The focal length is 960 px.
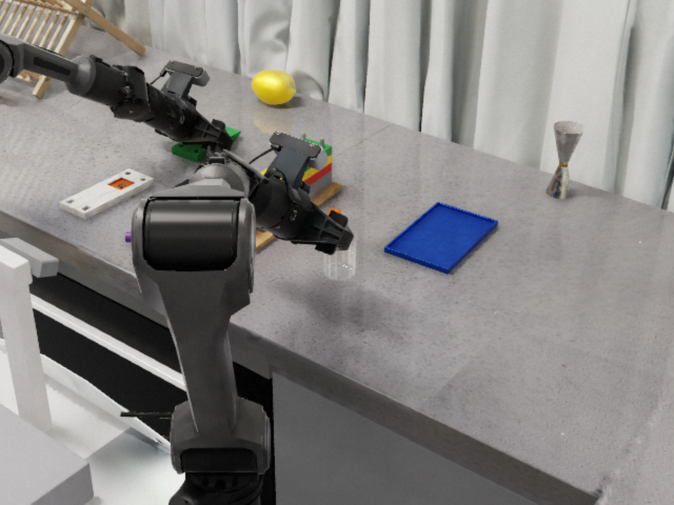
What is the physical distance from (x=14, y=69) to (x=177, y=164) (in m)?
0.378

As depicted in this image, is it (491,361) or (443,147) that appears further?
(443,147)

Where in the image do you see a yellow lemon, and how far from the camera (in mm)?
(269, 85), 1753 mm

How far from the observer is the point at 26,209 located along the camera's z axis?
144.8 cm

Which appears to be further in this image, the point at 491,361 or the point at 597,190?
the point at 597,190

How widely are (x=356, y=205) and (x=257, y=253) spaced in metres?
0.199

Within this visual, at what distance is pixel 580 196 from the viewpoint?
1508mm

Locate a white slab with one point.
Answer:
(90, 199)

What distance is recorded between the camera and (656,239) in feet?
4.591

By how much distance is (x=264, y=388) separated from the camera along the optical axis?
127.2cm

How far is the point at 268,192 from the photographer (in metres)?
1.071

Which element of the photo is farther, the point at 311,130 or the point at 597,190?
the point at 311,130

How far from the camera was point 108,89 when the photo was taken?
1.380m

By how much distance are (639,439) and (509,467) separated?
0.149 metres

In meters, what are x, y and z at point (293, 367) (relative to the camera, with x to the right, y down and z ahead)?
(-0.054, 0.142, 1.180)

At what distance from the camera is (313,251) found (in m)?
1.358

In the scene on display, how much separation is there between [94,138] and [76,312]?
339mm

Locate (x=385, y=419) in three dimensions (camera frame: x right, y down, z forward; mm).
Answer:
(57, 194, 1116)

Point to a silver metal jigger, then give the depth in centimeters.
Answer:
(567, 133), 147.9 centimeters

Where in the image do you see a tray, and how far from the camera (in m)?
(435, 247), 1.363 m

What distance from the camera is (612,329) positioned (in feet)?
3.970

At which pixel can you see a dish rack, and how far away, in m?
[125,39], 1.931 m
